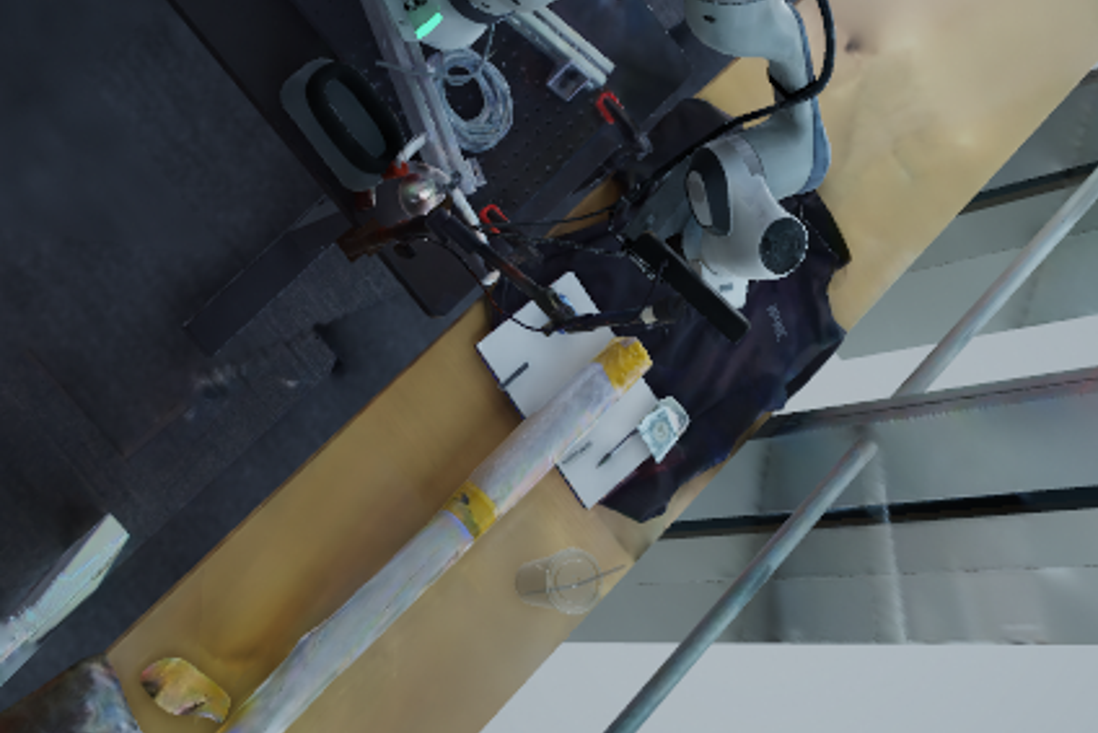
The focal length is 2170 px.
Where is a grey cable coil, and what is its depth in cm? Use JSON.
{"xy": [493, 86], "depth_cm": 306.1}
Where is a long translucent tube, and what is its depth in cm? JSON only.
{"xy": [571, 423], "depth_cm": 315.4}
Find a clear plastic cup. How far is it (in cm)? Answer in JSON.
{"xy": [532, 584], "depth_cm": 310.2}
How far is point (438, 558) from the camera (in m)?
3.027
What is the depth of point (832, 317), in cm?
351.3
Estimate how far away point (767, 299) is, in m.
3.429
